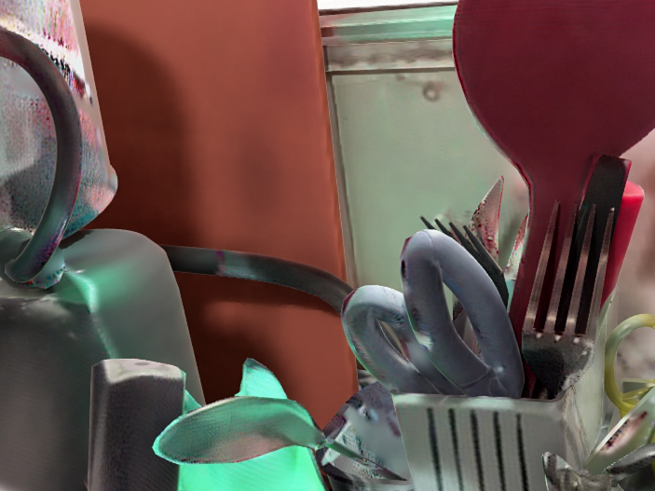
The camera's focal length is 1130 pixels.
### Distance of the metal spoon at (224, 420) from the lens? (Unit: m)
approx. 0.359 meters

### The grey scissors at (439, 261): less than 0.5 meters from camera? Reply YES or NO.
YES

### Quick one: depth of the surface at (326, 153)? (Unit: m)
approx. 0.542 meters

### How far is the surface at (50, 138) from me, looking through this camera? (Unit: m)
approx. 0.434 meters

